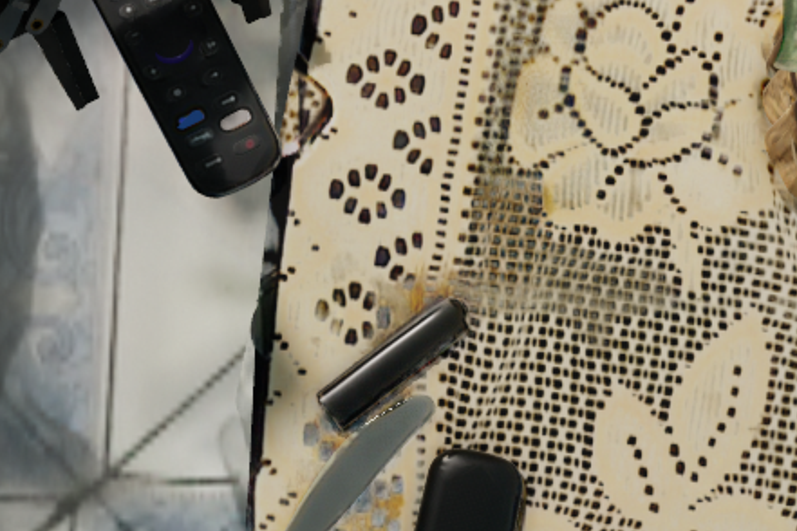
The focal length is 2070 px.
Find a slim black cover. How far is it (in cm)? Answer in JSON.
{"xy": [398, 347], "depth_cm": 97.1}
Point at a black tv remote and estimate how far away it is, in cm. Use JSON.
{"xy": [150, 40], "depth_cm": 97.5}
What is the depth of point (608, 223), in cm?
99.4
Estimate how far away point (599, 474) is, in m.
0.976
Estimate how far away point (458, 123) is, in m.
0.996
